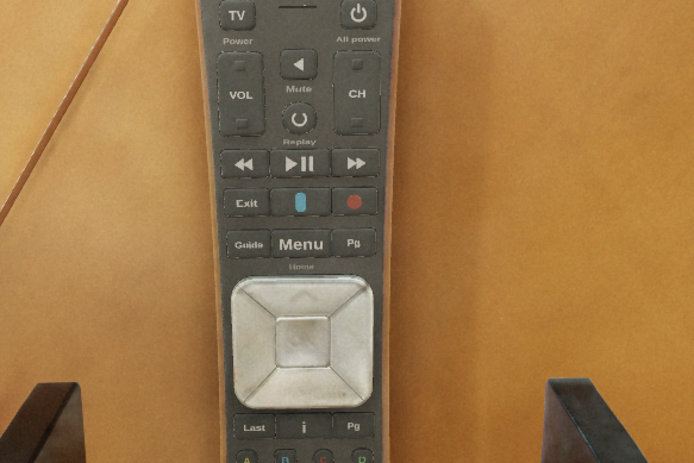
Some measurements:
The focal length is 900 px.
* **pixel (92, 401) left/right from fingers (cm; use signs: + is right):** -6
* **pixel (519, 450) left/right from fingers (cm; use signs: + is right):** +6
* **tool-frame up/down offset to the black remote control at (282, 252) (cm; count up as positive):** +1
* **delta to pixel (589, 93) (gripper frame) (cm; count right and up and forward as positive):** (+7, +4, +8)
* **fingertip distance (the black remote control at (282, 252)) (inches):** 2
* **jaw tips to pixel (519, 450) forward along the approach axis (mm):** 80
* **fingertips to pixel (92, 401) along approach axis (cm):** 8
